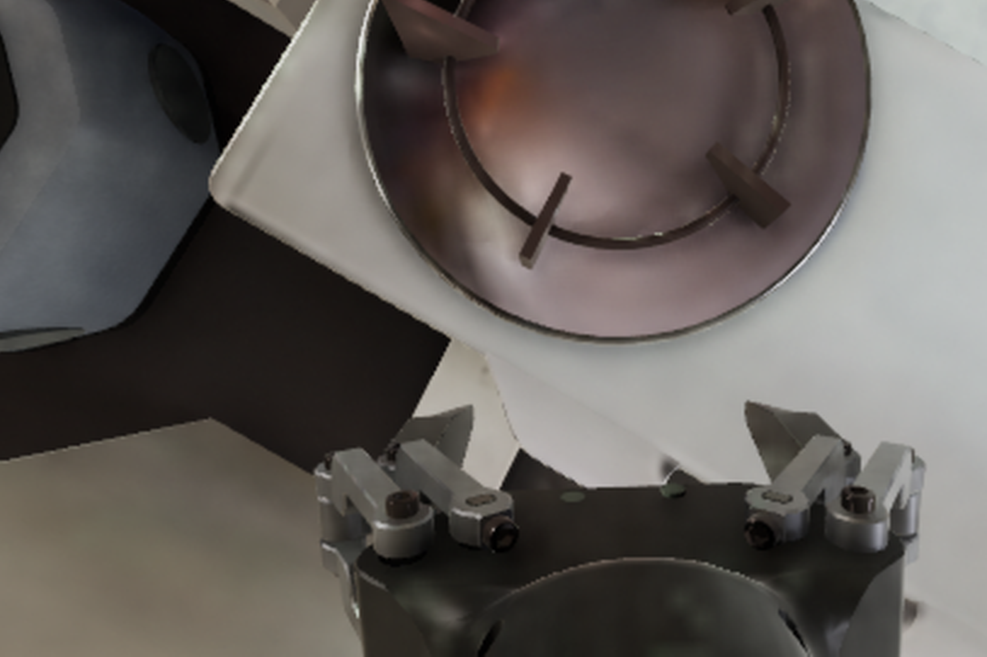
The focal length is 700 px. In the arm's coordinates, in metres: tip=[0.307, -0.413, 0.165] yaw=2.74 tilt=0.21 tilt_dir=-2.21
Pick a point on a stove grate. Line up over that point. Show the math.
Stove grate: at (435, 44)
Spot straight below the gripper: (594, 386)
Gap right in the picture ~ -0.064 m
Gap up in the picture ~ 0.141 m
Picture right, in the arm's axes = (cos(yaw), sin(yaw)) = (cos(2.74), sin(2.74)) = (-0.920, 0.391)
Picture up, in the arm's axes = (-sin(yaw), cos(yaw)) = (-0.391, -0.920)
Move = gap right * picture right + gap up * picture up = -0.064 * (-0.920, 0.391) + 0.141 * (-0.391, -0.920) = (0.004, -0.155) m
Goal = tip + move = (0.307, -0.413) + (0.004, -0.155) = (0.311, -0.568) m
Distance to move = sqrt(0.004**2 + (-0.155)**2) = 0.155 m
Already lined up (within 0.02 m)? 0.155 >= 0.02, so no
